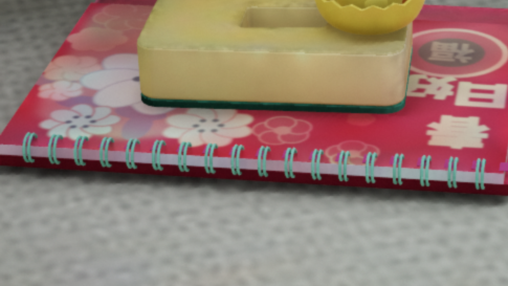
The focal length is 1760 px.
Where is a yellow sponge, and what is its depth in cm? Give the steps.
Position in the image: (262, 44)
Edge pixels: (137, 43), (412, 51)
Span in the image = sqrt((412 - 137)^2 + (51 - 43)^2) = 275 px
Real span: about 11.4 cm
Depth = focal length * real span / span in the image = 1760 * 11.4 / 275 = 73.0 cm
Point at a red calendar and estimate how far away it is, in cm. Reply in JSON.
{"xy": [468, 139], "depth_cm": 70.8}
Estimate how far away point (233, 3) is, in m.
0.767
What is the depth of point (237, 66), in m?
0.728
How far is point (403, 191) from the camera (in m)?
0.698
